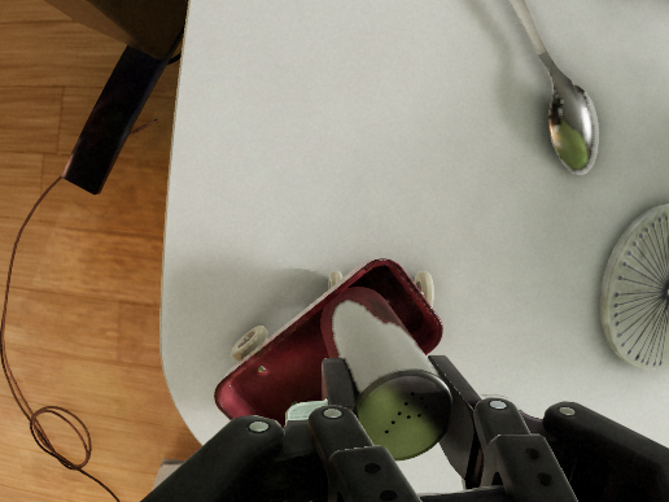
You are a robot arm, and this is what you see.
Tell me the along-axis distance from the gripper's tips to the metal spoon seen at (584, 134). I need it in centimetres. Just the number. Answer: 7.5
I'm the arm. In my wrist camera, how far is the metal spoon seen at (584, 134) above or below where I'm pointing in centimetres? Just the number. Positive means up. Answer: 9.3
Tool tip moves 13 cm along its heading. Still short of the round patterned disc seen at (657, 311) afterwards? (Y/N) Answer: N
Where's the round patterned disc seen at (657, 311) relative to the claw, left or right? Answer: right
